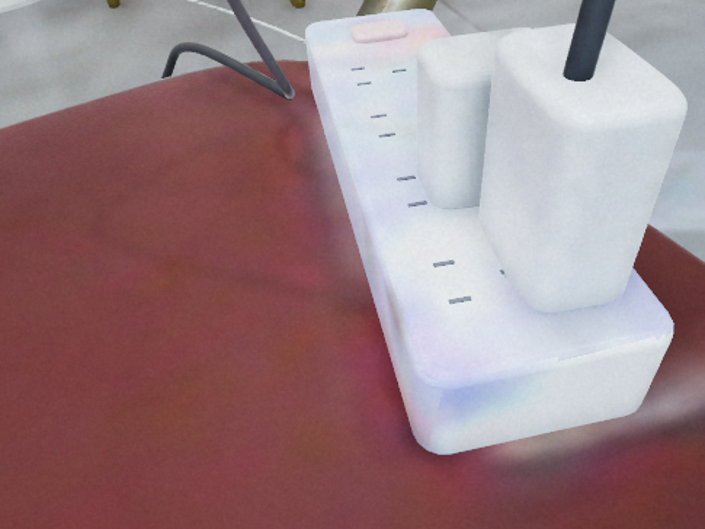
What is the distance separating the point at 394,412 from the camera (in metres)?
0.140

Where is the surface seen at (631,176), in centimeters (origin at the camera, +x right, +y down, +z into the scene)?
(4.8, -1.5, 10.1)

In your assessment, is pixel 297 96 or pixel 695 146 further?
pixel 695 146

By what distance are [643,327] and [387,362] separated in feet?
0.200

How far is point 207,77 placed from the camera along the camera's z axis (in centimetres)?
28.8

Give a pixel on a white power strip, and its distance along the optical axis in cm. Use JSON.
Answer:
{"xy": [478, 343], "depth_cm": 11.8}

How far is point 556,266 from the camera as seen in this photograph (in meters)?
0.113

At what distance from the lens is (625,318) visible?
0.120 m

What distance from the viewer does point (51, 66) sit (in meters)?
1.356

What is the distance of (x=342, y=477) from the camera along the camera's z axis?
0.130 metres

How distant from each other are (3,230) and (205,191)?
0.071 metres

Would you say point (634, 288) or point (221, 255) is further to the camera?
point (221, 255)

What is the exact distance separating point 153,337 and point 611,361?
117 mm

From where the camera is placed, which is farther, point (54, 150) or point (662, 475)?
point (54, 150)

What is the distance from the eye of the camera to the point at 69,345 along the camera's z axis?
16.6 centimetres

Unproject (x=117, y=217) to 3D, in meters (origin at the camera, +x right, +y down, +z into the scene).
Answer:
(-0.082, -0.016, 0.208)

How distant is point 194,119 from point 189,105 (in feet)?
0.050

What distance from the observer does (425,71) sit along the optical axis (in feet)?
0.443
